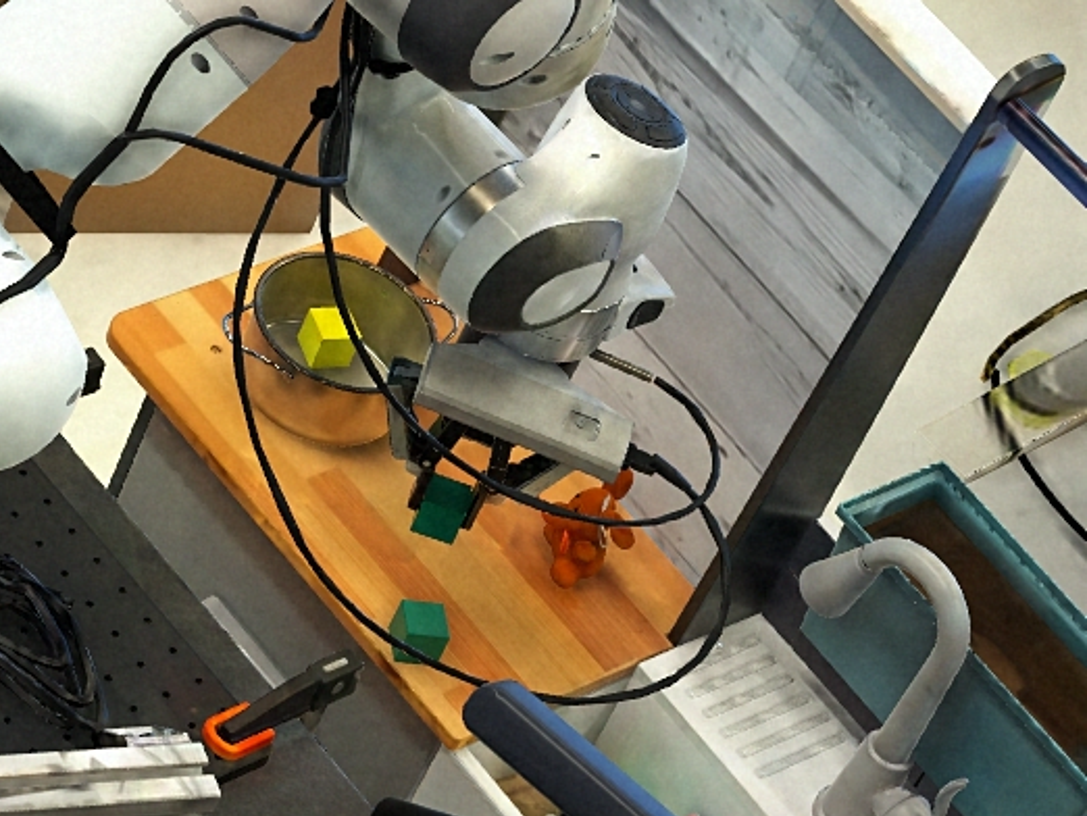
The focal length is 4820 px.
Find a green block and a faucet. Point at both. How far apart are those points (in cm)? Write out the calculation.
Green block: pixel (452, 506), depth ≈ 307.9 cm
Faucet: pixel (836, 583), depth ≈ 305.4 cm
Offset across the image ≈ 24.7 cm
Depth offset = 307.9 - 305.4 = 2.5 cm
Distance = √(offset across the image² + depth offset²) = √(24.7² + 2.5²) = 24.8 cm
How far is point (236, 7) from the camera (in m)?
2.374
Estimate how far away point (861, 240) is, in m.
3.027
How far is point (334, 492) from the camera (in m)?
3.193
